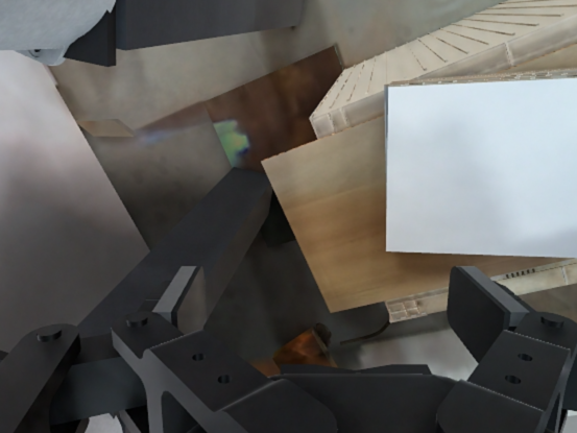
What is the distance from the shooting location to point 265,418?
0.063m

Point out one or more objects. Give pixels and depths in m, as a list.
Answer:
- beige slatted platform (363, 98): 0.634 m

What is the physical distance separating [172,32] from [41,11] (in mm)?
173

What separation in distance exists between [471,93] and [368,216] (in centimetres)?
24.9

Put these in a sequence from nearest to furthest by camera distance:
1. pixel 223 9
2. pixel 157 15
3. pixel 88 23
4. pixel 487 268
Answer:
pixel 88 23
pixel 157 15
pixel 223 9
pixel 487 268

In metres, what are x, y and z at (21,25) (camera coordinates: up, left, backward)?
(0.144, 0.201, -0.321)

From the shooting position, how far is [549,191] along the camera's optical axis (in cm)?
55.8

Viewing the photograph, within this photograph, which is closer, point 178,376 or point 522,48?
point 178,376

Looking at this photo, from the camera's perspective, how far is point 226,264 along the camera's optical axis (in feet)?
3.377

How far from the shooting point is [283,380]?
2.84 inches

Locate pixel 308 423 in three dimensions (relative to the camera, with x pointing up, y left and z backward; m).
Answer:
(-0.029, -0.003, -0.062)

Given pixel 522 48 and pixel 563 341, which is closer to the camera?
pixel 563 341

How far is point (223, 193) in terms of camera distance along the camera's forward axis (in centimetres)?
123.0

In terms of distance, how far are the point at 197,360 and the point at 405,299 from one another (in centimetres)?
72.6

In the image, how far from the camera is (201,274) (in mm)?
147

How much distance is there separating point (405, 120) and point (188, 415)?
0.524 metres

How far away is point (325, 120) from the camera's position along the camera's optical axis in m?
0.659

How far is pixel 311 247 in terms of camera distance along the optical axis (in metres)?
0.749
